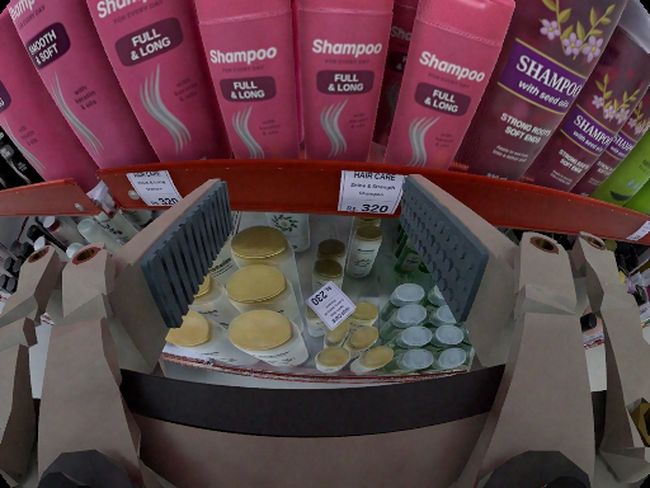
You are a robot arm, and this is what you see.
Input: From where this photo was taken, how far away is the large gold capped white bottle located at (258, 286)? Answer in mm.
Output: 242 mm
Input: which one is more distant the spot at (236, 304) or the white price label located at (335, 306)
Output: The white price label located at (335, 306)
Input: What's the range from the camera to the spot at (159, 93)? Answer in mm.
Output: 113 mm
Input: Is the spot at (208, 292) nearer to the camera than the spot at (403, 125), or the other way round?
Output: The spot at (403, 125)
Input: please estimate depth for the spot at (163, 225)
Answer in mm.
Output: 58 mm
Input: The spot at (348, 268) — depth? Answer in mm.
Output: 463 mm
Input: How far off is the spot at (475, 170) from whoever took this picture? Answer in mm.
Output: 157 mm
